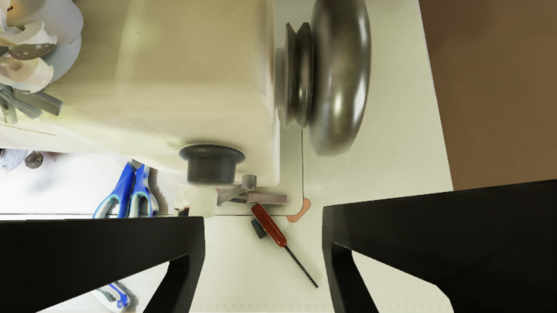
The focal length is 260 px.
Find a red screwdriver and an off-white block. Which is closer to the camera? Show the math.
Red screwdriver: pixel (260, 214), depth ≈ 32.2 cm
Off-white block: pixel (183, 205), depth ≈ 26.8 cm
Depths: 26.8 < 32.2
Closer to the camera: off-white block
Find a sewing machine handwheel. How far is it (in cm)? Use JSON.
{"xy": [327, 99], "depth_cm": 14.1}
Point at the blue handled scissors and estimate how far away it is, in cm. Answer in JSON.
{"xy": [124, 197], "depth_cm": 33.0}
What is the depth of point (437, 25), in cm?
137.3
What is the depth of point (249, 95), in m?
0.138
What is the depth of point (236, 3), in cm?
15.3
